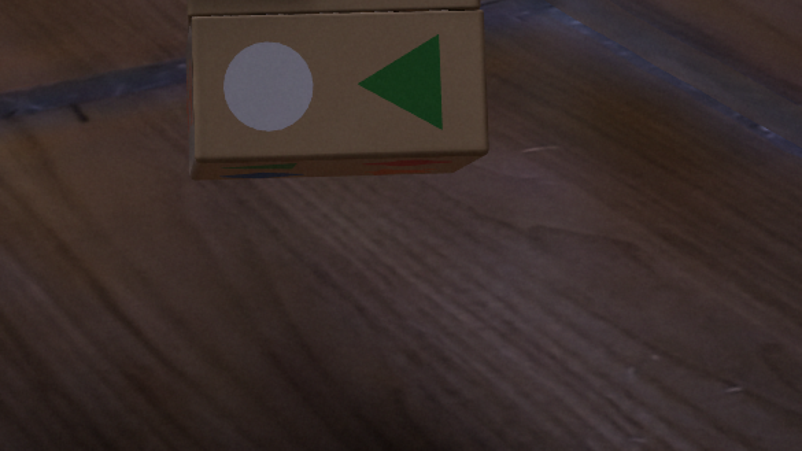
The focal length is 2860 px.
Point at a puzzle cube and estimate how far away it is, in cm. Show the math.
Location: (369, 15)
Opposite edges: (188, 26), (483, 18)
Size in the image = √((483 − 188)² + (26 − 18)²) = 295 px
True size ≈ 5.0 cm
Distance from the camera = focal length × true size / size in the image = 2860 × 5.0 / 295 = 48.5 cm
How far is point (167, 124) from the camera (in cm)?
77.4
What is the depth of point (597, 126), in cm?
76.0
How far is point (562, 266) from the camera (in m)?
0.679
